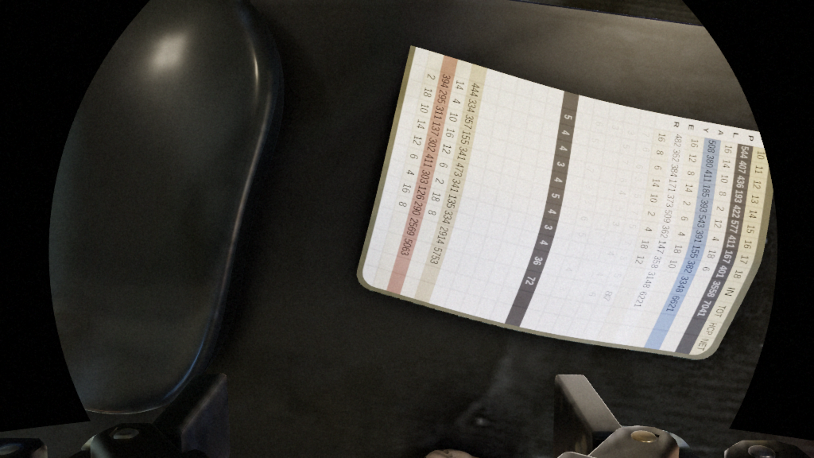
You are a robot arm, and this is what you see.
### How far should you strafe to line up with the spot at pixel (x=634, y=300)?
right by 9.5 centimetres

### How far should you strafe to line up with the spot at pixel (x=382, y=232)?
left by 0.6 centimetres

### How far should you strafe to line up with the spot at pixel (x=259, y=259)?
left by 5.6 centimetres

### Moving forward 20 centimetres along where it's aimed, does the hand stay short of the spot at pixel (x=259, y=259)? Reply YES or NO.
NO

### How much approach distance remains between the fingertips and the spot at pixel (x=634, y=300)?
10.2 centimetres

